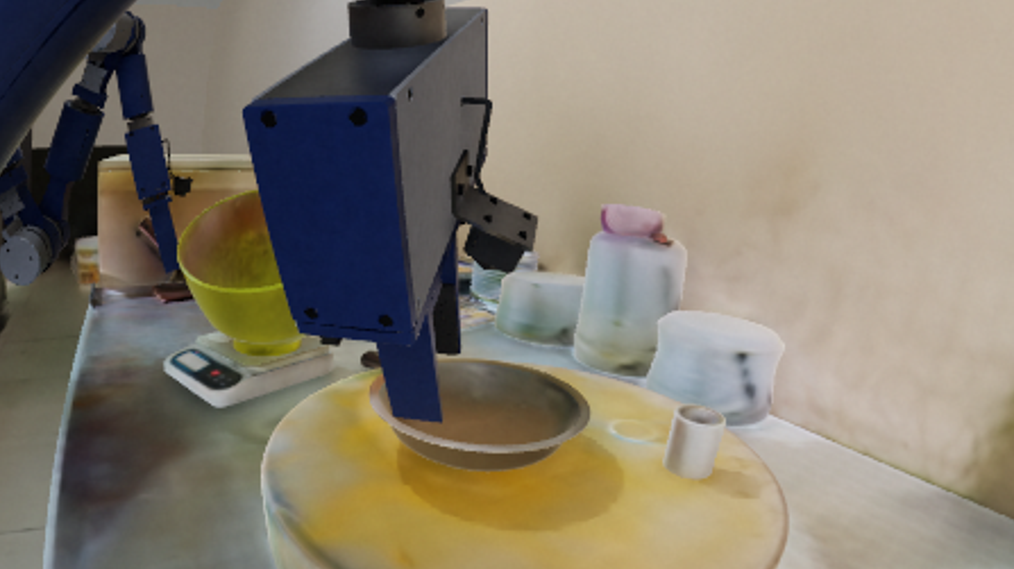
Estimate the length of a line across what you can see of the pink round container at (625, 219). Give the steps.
Actual size: about 9.1 cm
Edge pixels: (601, 216), (664, 226)
Apparent size = sqrt((664 - 601)^2 + (226 - 216)^2) = 64 px
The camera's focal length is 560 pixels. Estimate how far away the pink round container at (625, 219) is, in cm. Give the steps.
Depth = focal length * actual size / apparent size = 560 * 9.1 / 64 = 79.6 cm
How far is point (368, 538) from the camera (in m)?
0.305
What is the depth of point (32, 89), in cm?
7.0
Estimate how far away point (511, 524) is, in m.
0.340
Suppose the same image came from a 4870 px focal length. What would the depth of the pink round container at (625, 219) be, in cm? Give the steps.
Depth = focal length * actual size / apparent size = 4870 * 9.1 / 64 = 692.5 cm
